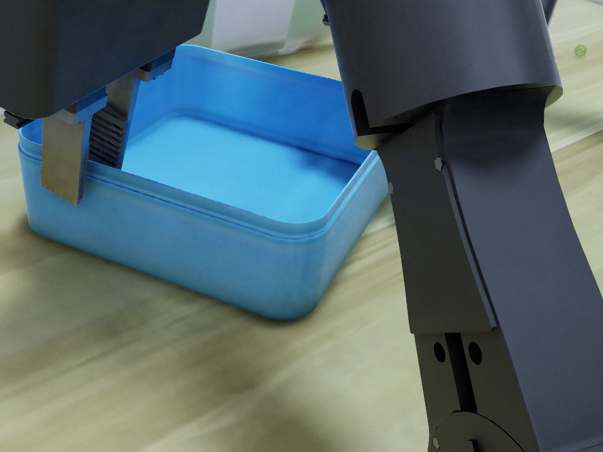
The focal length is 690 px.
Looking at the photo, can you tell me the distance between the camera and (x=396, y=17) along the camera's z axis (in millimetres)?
178

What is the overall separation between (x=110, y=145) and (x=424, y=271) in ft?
0.770

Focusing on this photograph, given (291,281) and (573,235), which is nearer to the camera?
(573,235)

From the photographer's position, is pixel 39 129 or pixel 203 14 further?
pixel 39 129

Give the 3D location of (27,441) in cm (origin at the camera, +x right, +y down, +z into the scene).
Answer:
(-11.6, 9.2, 29.1)

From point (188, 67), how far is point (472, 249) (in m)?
0.404

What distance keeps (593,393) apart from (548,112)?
524 mm

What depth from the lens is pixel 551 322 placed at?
0.172 meters

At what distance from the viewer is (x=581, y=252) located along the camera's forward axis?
0.182 m

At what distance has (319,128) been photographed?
519mm

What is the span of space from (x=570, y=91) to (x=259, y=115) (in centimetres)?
34.9

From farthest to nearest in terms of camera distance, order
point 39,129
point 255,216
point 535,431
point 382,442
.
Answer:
point 39,129 > point 255,216 > point 382,442 > point 535,431

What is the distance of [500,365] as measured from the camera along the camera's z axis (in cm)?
17.0

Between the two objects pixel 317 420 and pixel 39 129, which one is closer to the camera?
pixel 317 420

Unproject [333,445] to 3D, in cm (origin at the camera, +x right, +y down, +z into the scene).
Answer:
(1.4, 9.8, 30.6)

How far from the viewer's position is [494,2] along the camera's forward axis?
0.573 ft

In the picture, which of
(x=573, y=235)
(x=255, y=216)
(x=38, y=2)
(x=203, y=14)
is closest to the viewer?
(x=573, y=235)

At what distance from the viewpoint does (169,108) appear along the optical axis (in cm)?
54.6

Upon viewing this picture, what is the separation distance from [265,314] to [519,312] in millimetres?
214

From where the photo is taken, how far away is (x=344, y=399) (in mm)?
329

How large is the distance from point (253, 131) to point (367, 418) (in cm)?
28.4

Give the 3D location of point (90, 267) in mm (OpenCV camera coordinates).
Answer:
(-120, 24, 391)

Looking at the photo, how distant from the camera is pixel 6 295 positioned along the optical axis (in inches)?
14.33
